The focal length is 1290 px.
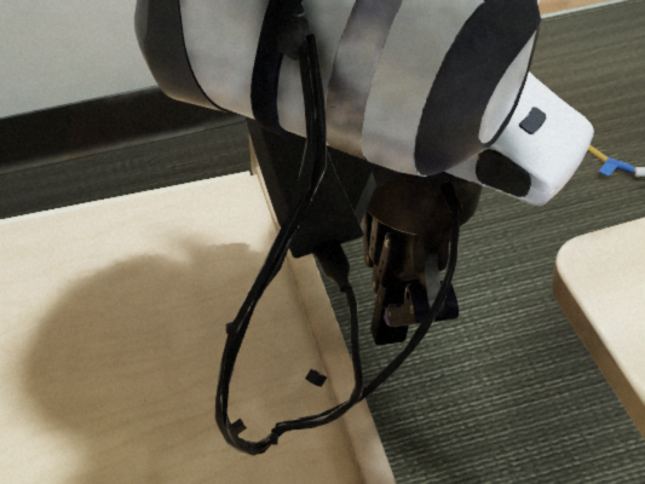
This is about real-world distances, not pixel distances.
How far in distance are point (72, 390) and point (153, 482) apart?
0.299 feet

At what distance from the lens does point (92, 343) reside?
2.780ft

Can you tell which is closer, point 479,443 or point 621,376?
point 621,376

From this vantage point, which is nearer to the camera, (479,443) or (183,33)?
(183,33)

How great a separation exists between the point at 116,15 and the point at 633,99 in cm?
83.6

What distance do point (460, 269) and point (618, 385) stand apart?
1150 millimetres

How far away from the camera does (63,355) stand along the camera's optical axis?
841 mm

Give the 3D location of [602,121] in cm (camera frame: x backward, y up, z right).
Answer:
(-204.1, 19.1, 44.4)

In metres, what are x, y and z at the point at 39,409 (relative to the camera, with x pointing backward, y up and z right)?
(-0.810, -0.105, -0.178)

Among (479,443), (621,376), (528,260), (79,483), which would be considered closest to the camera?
(621,376)

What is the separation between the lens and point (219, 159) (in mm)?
1994

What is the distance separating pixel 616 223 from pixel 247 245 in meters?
1.089

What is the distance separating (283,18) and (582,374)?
1.214m

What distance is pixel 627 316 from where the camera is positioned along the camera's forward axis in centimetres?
69.0

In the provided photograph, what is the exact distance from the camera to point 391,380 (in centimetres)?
168.7

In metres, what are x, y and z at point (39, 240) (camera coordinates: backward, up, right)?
(-0.915, 0.001, -0.201)

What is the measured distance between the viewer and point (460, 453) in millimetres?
1606

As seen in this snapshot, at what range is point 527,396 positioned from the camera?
1665mm

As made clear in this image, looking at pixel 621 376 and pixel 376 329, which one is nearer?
pixel 621 376

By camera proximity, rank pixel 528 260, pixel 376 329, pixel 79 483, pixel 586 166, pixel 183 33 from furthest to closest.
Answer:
pixel 586 166, pixel 528 260, pixel 376 329, pixel 79 483, pixel 183 33

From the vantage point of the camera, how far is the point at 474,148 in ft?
1.932

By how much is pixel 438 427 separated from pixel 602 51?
83.7cm

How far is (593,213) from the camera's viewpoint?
1.897m
